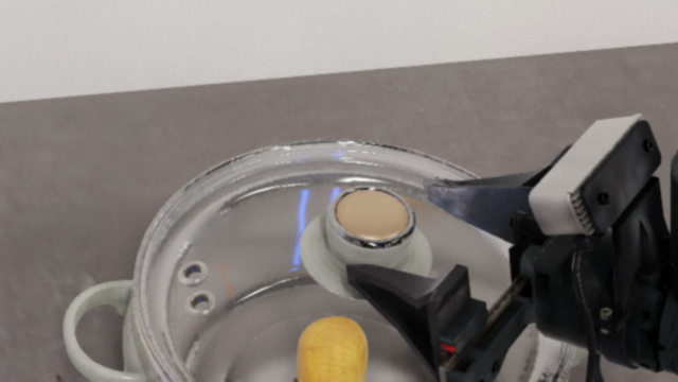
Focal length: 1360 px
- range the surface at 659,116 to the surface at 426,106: 19 cm
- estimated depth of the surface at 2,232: 92 cm
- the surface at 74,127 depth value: 101 cm
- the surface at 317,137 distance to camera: 103 cm
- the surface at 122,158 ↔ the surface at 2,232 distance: 11 cm
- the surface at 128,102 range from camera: 104 cm
